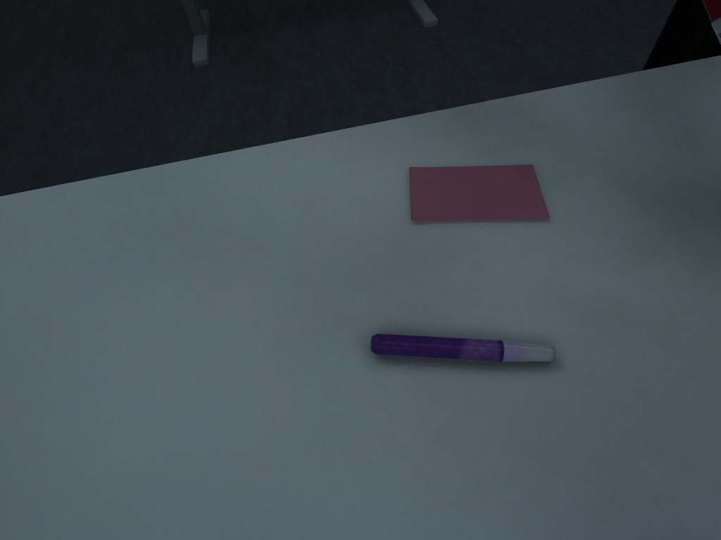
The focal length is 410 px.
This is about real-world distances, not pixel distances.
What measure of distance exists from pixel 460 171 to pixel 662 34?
538mm

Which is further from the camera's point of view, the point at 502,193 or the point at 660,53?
the point at 660,53

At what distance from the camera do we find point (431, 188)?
402 mm

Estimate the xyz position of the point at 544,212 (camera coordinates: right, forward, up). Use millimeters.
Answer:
(166, 372, 52)

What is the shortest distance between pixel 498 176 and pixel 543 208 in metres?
0.057

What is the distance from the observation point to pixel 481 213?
37.8cm

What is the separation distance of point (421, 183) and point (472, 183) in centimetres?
5.0

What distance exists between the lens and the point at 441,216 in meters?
0.379

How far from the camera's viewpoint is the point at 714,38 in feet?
2.061

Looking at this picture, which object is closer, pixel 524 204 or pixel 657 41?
pixel 524 204

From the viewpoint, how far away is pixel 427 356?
292mm

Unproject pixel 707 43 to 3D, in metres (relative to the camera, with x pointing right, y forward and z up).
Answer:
(0.535, 0.637, 0.350)

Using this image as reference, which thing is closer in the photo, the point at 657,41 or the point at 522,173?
the point at 522,173

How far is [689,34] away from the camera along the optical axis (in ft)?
2.110

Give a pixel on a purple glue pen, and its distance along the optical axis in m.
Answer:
[412, 344], 0.291 m

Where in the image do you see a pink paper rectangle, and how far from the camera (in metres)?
(464, 189), 0.398 metres

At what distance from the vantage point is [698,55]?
653 mm

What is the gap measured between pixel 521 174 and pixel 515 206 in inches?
1.82

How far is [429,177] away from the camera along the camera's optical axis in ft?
1.349
